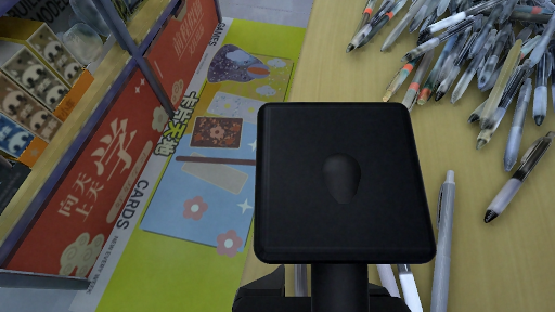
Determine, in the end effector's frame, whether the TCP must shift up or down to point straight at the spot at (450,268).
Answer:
down
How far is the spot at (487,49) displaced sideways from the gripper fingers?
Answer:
24.8 centimetres to the right
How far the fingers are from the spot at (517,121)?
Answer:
28.8 centimetres
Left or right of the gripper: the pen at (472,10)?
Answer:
right
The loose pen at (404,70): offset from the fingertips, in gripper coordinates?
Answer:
13.9 centimetres to the right, 17.0 centimetres up, 15.2 centimetres forward
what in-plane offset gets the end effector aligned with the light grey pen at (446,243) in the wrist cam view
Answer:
12.7 centimetres to the right, 0.5 centimetres up
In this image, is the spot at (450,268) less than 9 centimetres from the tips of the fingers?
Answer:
no
